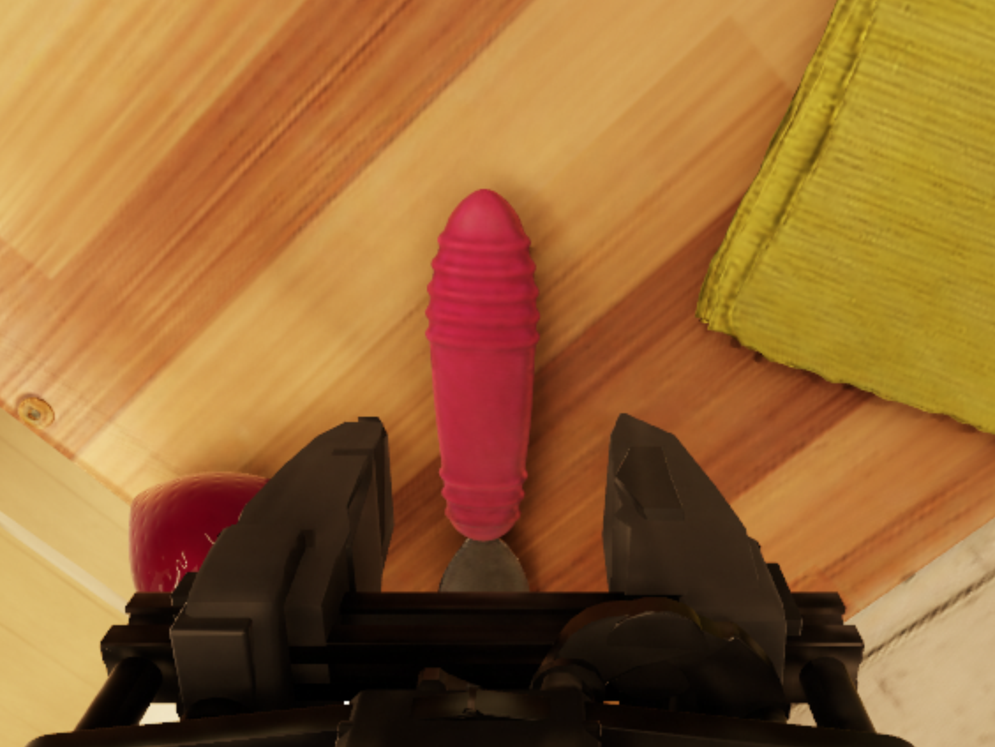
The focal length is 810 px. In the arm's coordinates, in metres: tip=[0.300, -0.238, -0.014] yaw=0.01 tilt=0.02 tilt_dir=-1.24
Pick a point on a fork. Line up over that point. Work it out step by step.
Fork: at (475, 389)
Where the gripper would land: (501, 408)
Error right in the picture ≈ -0.005 m
Error up in the picture ≈ 0.004 m
Picture right, in the arm's axes = (cos(yaw), sin(yaw)) = (cos(0.01), sin(0.01)) = (1.000, 0.010)
Picture up, in the arm's axes = (-sin(yaw), cos(yaw)) = (-0.010, 1.000)
Move = error right × picture right + error up × picture up = -0.005 × (1.000, 0.010) + 0.004 × (-0.010, 1.000) = (-0.005, 0.004) m
Goal = tip + move = (0.300, -0.238) + (-0.005, 0.004) = (0.295, -0.234) m
Length of the move = √((-0.005)² + 0.004²) = 0.006 m
Already lined up (within 0.02 m)? 0.006 < 0.02, so yes
